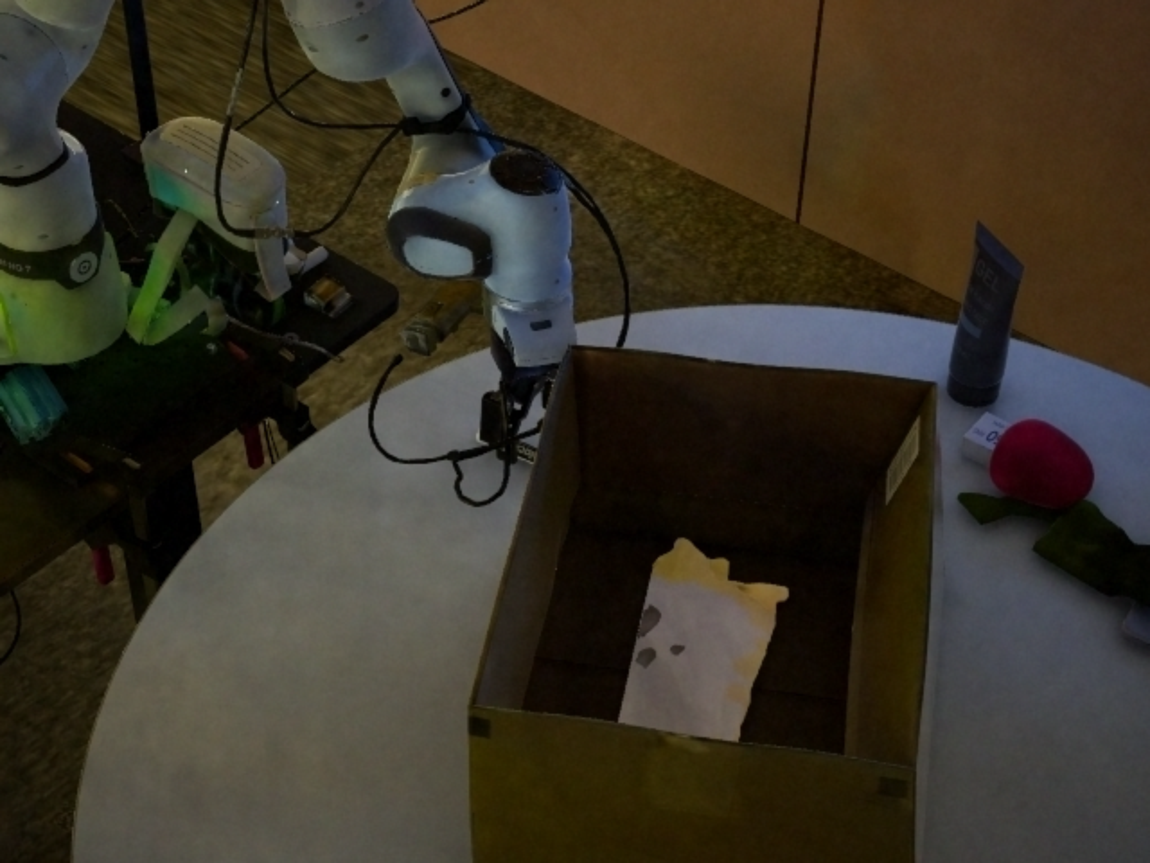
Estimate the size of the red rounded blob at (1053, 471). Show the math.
Real size ≈ 10.6 cm
Opposite edges: (997, 443), (1090, 490)
Size in the image = √((1090 - 997)² + (490 - 443)²) = 104 px
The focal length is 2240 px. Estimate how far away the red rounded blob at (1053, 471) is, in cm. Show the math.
Distance from the camera = focal length × real size / size in the image = 2240 × 10.6 / 104 = 228.3 cm
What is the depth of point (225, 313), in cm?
242.8
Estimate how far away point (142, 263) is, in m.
2.548
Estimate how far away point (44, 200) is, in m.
2.241
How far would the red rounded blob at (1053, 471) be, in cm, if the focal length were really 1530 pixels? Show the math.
Distance from the camera = focal length × real size / size in the image = 1530 × 10.6 / 104 = 155.9 cm
